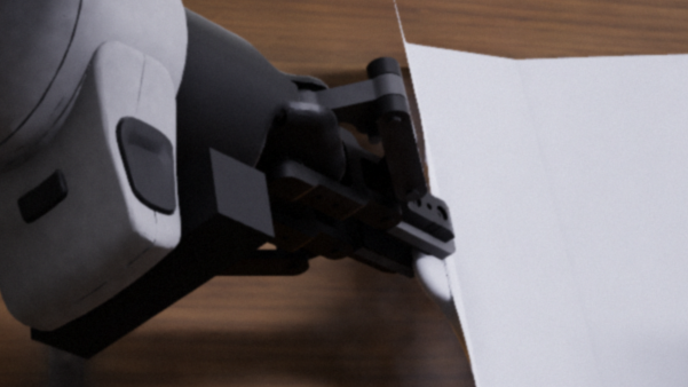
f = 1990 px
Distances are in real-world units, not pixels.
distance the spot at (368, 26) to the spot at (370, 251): 19.1 centimeters.
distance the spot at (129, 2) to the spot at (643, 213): 33.1 centimeters.
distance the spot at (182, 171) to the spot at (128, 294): 4.6 centimeters.
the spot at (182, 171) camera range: 63.5 centimeters.
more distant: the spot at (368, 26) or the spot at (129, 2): The spot at (368, 26).
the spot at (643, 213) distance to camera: 89.2 centimeters.
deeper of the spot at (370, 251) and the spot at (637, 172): The spot at (637, 172).
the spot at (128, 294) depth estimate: 64.8 centimeters.
